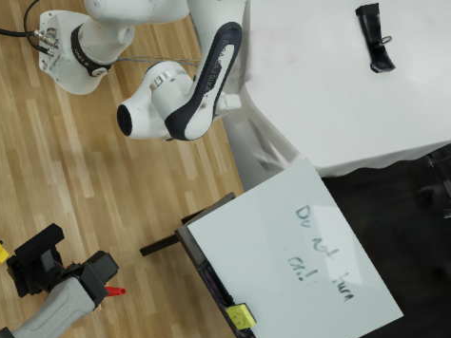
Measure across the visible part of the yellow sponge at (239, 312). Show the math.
Real span ≈ 5.7 cm
Edges: (234, 304), (248, 327)
Span in the image = sqrt((248 - 234)^2 + (327 - 304)^2) = 27 px
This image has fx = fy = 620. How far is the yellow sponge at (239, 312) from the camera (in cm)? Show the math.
Depth = focal length * real span / span in the image = 620 * 5.7 / 27 = 130.9 cm
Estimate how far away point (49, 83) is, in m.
1.535
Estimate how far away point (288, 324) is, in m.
1.361
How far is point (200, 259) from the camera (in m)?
1.369
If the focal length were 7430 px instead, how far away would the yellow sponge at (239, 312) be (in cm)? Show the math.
Depth = focal length * real span / span in the image = 7430 * 5.7 / 27 = 1568.6 cm
